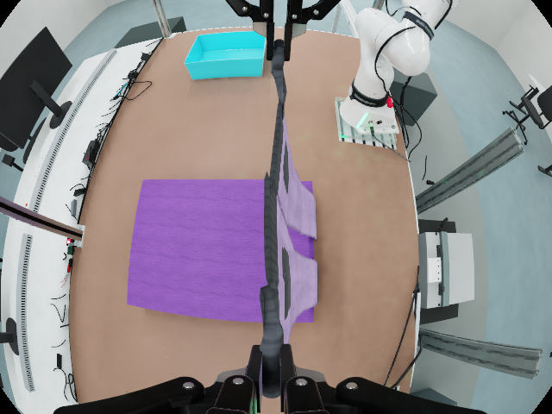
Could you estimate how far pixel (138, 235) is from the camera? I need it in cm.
53.8 centimetres or so.
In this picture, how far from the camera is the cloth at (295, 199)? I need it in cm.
41.8 centimetres, roughly.
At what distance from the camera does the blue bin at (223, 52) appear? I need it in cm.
About 88.6 centimetres from the camera.
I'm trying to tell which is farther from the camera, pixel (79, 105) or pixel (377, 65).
Pixel (79, 105) lies farther out.
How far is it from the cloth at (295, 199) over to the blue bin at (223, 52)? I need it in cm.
It comes to 90.8 centimetres.
